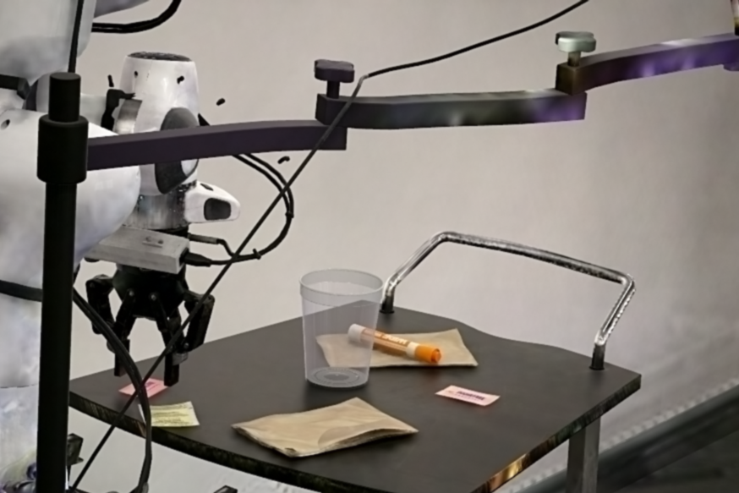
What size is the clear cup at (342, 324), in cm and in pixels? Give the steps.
Real size ≈ 13.7 cm
Edges: (342, 268), (342, 389)
Apparent size = 389 − 268 = 121 px
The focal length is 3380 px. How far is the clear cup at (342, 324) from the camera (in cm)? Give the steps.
Distance from the camera = focal length × real size ÷ apparent size = 3380 × 13.7 ÷ 121 = 382.7 cm
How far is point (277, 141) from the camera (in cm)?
279.1
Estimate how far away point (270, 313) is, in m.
5.067
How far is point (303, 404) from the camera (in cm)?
358.8
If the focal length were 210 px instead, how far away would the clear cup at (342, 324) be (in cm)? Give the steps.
Distance from the camera = focal length × real size ÷ apparent size = 210 × 13.7 ÷ 121 = 23.8 cm
